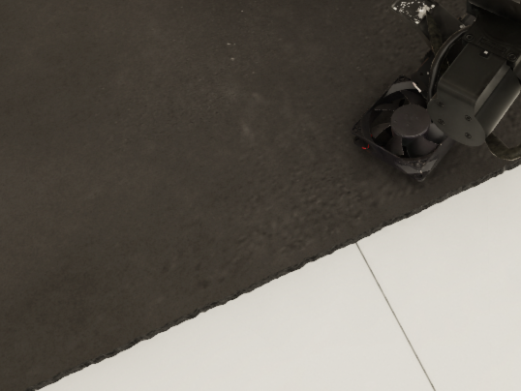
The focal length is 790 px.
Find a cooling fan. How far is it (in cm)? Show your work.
Position in the image: (423, 134)
Edge pixels: (373, 102), (438, 162)
Size in pixels = √((438 - 373)² + (162 - 102)²) = 88 px
Physical size ≈ 9.8 cm
Depth = focal length × physical size / size in pixels = 790 × 9.8 / 88 = 88.0 cm
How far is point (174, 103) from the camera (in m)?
0.920
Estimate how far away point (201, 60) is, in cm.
95.6
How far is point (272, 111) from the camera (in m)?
0.900
